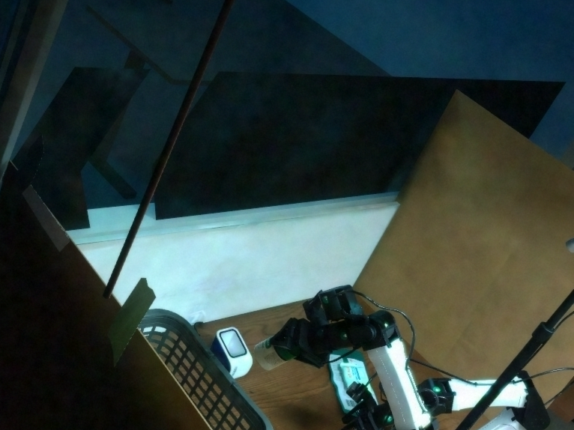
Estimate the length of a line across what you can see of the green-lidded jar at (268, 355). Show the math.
Actual size ≈ 6.4 cm
Edges: (261, 341), (275, 367)
Apparent size = √((275 − 261)² + (367 − 341)²) = 30 px
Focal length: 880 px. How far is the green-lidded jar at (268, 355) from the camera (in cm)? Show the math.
Depth = focal length × actual size / apparent size = 880 × 6.4 / 30 = 187.7 cm
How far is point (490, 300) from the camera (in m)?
2.742
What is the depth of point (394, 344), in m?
1.760
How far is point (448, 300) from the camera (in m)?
2.852
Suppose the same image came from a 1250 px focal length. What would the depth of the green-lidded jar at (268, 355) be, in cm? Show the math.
Depth = focal length × actual size / apparent size = 1250 × 6.4 / 30 = 266.7 cm
